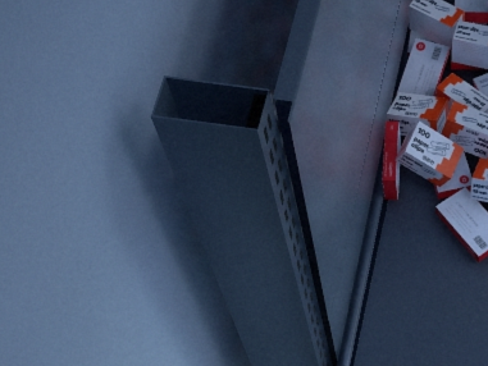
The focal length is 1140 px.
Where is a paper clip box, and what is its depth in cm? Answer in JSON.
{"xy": [445, 154], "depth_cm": 107.7}
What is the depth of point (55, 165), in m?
0.615
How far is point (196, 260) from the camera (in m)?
0.912
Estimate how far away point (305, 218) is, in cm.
83.6
